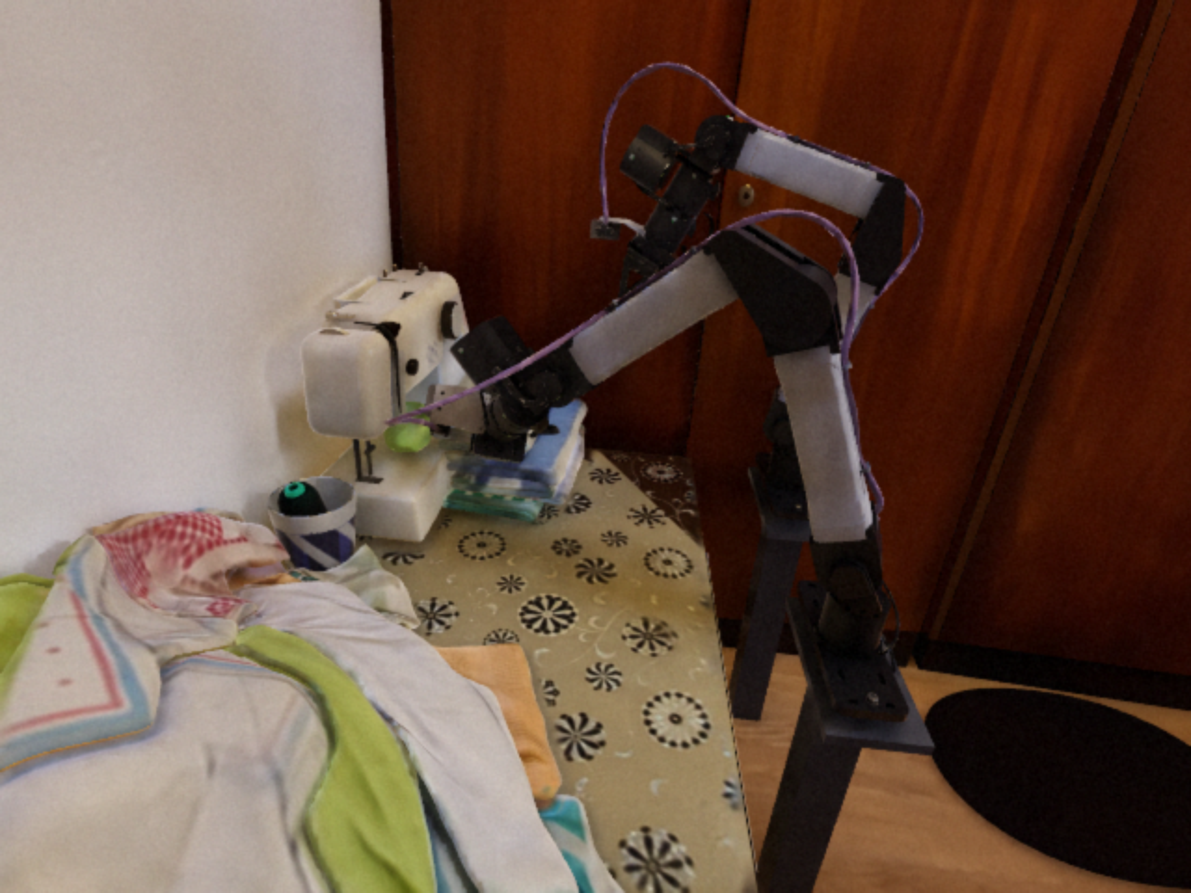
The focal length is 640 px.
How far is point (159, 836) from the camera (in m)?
0.293
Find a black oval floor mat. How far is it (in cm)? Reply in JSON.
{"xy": [1048, 752], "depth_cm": 117.7}
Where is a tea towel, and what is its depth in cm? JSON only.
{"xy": [60, 693], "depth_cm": 32.3}
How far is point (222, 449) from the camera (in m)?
0.698
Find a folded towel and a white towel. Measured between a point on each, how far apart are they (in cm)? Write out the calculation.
Folded towel: at (544, 490), depth ≈ 91.4 cm
White towel: at (503, 858), depth ≈ 39.9 cm
Offset across the image ≈ 19.4 cm
Depth offset = 91.4 − 39.9 = 51.5 cm
Distance = √(offset across the image² + depth offset²) = √(19.4² + 51.5²) = 55.0 cm
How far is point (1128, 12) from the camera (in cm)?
87.5
